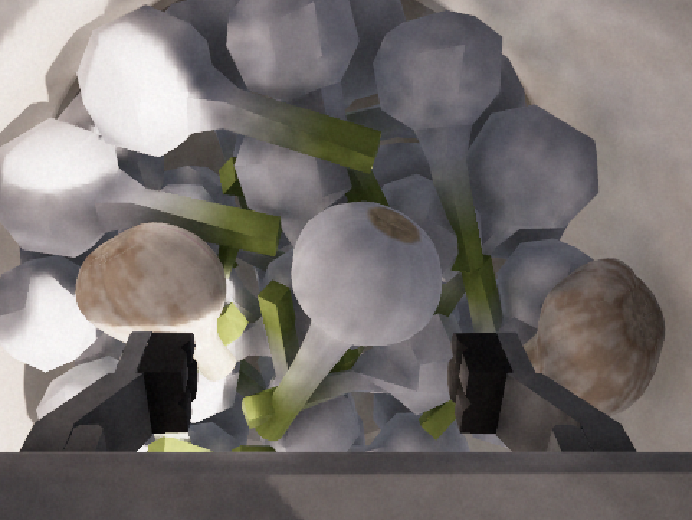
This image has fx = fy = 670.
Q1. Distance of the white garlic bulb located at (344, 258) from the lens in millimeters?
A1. 188 mm

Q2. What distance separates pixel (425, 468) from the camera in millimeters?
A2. 110 mm

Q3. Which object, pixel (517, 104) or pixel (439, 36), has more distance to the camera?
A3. Pixel (517, 104)

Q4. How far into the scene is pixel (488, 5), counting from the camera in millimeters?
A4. 214 mm

